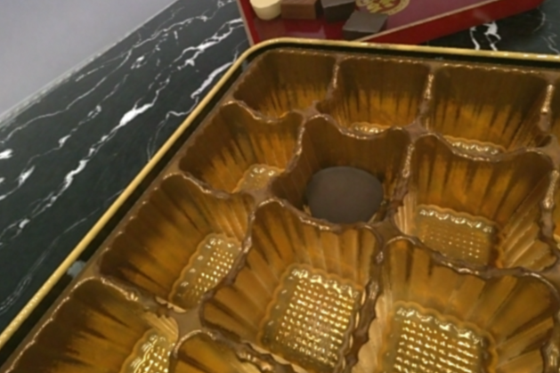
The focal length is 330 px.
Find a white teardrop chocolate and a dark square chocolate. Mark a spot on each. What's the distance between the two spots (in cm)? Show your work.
White teardrop chocolate: pixel (269, 11), depth: about 30.0 cm
Dark square chocolate: pixel (341, 6), depth: about 27.5 cm
Offset in the image plane: about 6.2 cm
Depth offset = 30.0 - 27.5 = 2.5 cm
Total distance = sqrt(offset in the image plane^2 + depth offset^2) = sqrt(6.2^2 + 2.5^2) = 6.7 cm
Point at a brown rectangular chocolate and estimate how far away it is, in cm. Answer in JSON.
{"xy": [288, 5], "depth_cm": 29.7}
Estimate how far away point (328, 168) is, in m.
0.150
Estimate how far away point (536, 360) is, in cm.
8.1
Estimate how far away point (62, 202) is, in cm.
20.6
